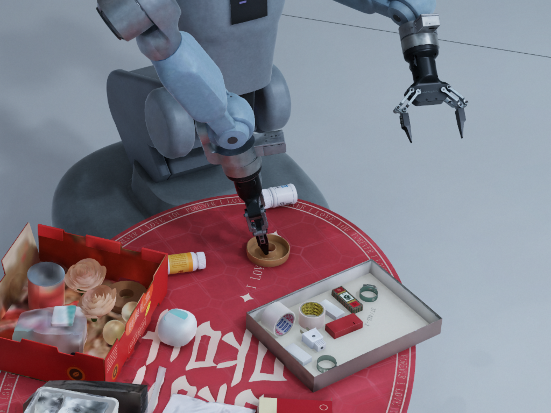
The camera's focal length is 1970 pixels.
Estimate, in the real 3D scene, the distance from the large white tape roll seen at x=282, y=315 to the white power plug seen at x=313, y=341. Give it in cm. -> 7
Is the white rounded container seen at x=177, y=331 small enough across to fit a 4 centimeters opening? -> No
Along the viewing direction, how far away is the white rounded container seen at x=177, y=331? Give it in cm. -> 353
